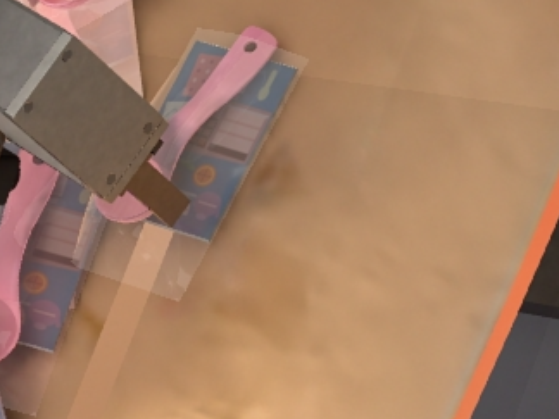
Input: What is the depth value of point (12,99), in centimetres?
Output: 158 cm
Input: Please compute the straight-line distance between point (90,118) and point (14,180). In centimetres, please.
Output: 9 cm
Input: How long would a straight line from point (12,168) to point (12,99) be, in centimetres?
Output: 11 cm
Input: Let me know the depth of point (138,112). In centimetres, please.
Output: 162 cm
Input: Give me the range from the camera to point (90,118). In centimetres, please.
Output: 160 cm
